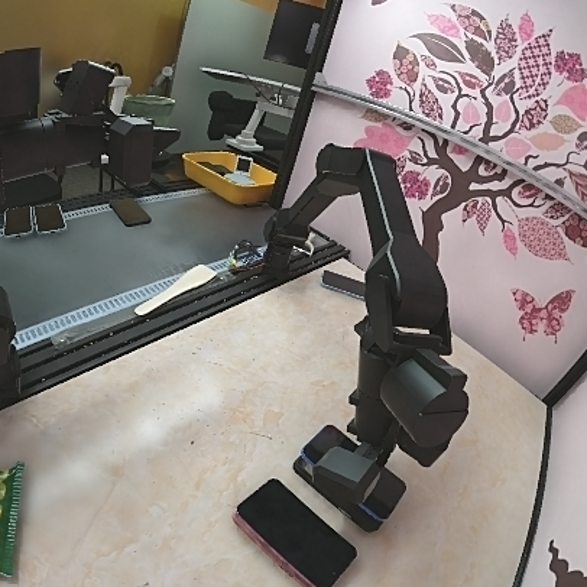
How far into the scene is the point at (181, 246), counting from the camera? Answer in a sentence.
It's about 78.5 centimeters away.
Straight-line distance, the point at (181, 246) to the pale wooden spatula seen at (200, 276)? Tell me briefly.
About 13.3 centimeters, straight-line.
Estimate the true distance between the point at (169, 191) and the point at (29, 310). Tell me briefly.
Approximately 64.7 centimeters.
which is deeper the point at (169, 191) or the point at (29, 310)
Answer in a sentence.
The point at (169, 191) lies farther out.
